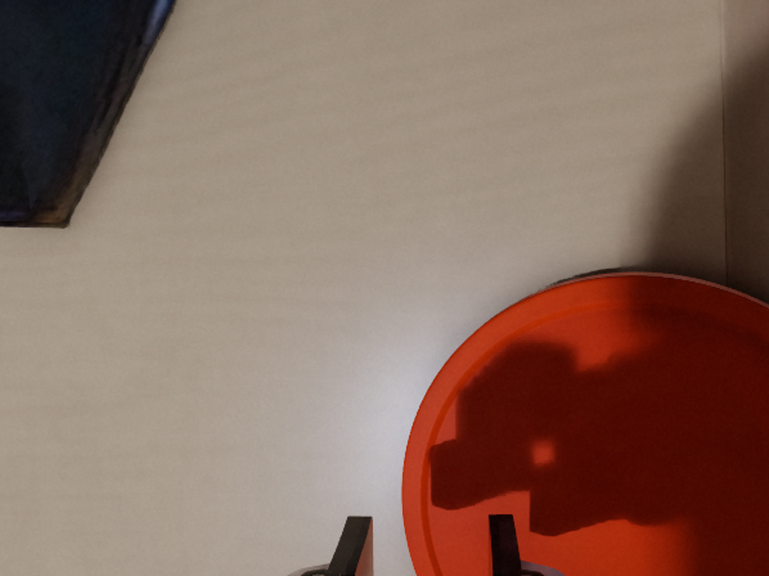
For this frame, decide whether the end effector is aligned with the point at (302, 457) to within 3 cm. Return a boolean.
false
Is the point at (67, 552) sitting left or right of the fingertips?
left
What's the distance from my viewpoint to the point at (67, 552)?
approx. 29.8 cm
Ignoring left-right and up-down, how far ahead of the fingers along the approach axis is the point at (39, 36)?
approx. 3.7 cm
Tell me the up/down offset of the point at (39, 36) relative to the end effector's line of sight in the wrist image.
16.2 cm up
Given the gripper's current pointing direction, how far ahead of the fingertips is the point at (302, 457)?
approx. 5.5 cm
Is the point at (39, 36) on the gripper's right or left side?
left
